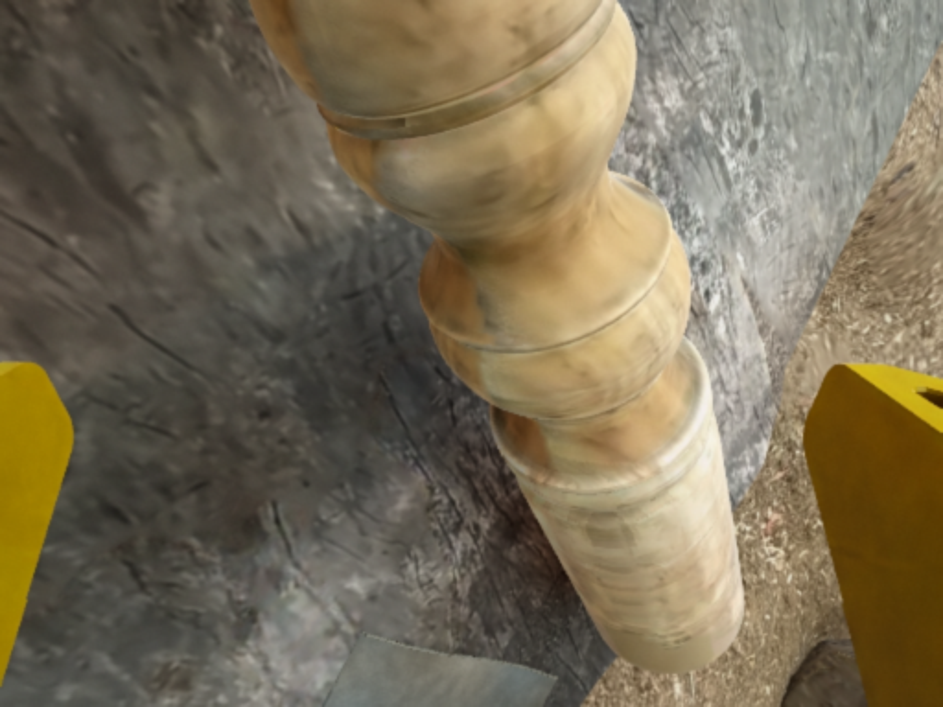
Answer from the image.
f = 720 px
How far the fingers are from the surface at (56,337)? No need to be exact.
17 centimeters
Do I correct left or right to get aligned with the surface at (35,297)?
Left
Which way is the surface at (492,185) from the fingertips, left or right, and how far? No need to be exact.
1 centimeter right
